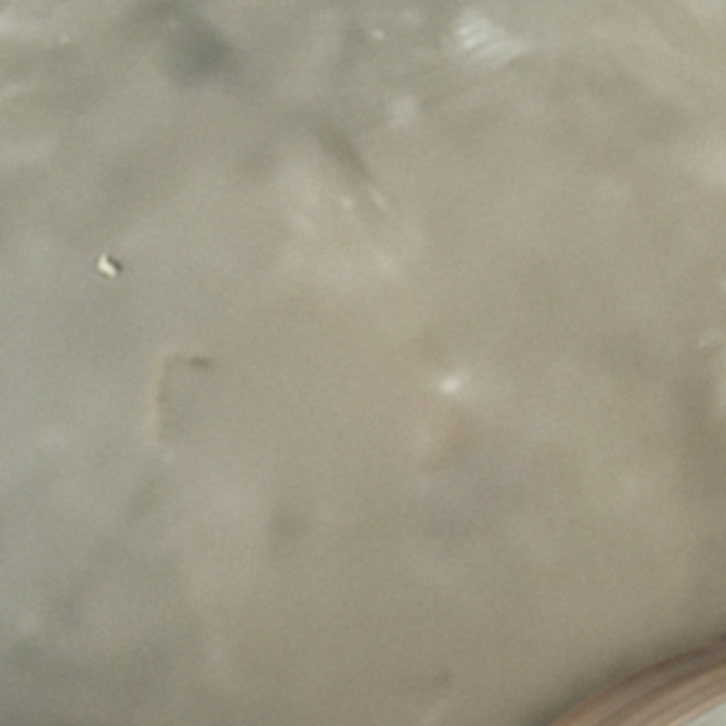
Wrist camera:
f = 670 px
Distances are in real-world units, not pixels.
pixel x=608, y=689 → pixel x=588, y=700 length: 0.4 centimeters.
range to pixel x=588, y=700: 9.7 centimeters.
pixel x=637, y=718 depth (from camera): 8.2 centimeters.
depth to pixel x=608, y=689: 9.7 centimeters.
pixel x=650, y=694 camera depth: 8.7 centimeters.
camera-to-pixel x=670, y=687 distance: 8.6 centimeters.
